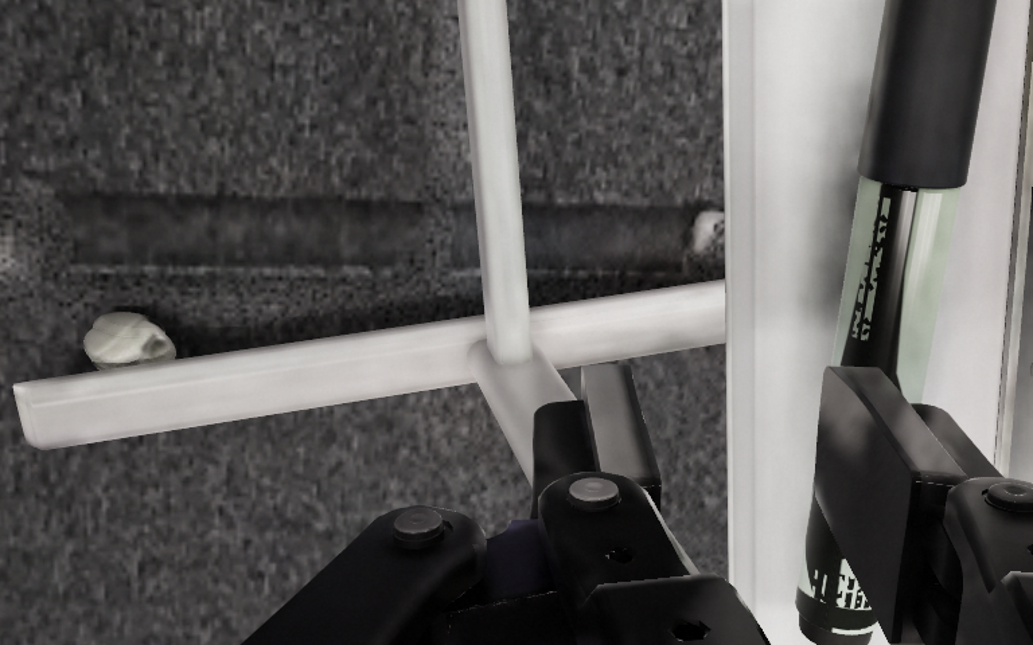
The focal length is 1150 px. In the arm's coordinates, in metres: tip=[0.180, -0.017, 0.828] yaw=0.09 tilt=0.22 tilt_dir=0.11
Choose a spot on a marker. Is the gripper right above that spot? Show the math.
Marker: at (909, 247)
Spot straight below the gripper: (331, 10)
Gap right in the image ≈ 0.048 m
Gap up in the image ≈ 0.015 m (as if seen from straight overhead; perspective puts the point's pixel below the landing spot)
Image right, in the arm's axes = (cos(yaw), sin(yaw)) = (cos(0.09), sin(0.09)) = (0.996, 0.090)
Image up, in the arm's axes = (-sin(yaw), cos(yaw)) = (-0.090, 0.996)
Move = gap right * image right + gap up * image up = 0.048 * (0.996, 0.090) + 0.015 * (-0.090, 0.996) = (0.046, 0.019) m
Target = tip + move = (0.180, -0.017) + (0.046, 0.019) = (0.226, 0.002) m
Distance to move = sqrt(0.046^2 + 0.019^2) = 0.050 m
Lined up (within 0.02 m)? 0.050 >= 0.02, so no
